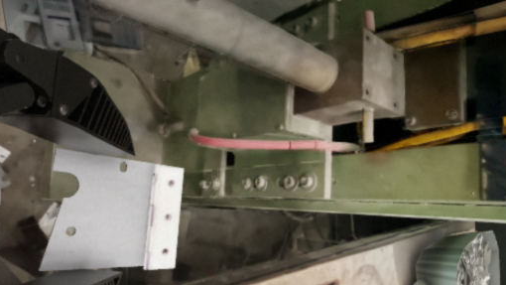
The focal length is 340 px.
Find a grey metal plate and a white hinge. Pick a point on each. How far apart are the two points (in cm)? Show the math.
Grey metal plate: at (102, 228), depth ≈ 17.6 cm
White hinge: at (165, 229), depth ≈ 19.5 cm
Offset in the image plane ≈ 2.8 cm
Depth offset = 19.5 − 17.6 = 1.9 cm
Distance = √(offset in the image plane² + depth offset²) = √(2.8² + 1.9²) = 3.4 cm
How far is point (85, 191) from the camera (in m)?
0.172
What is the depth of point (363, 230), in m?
1.672
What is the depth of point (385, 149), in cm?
53.9
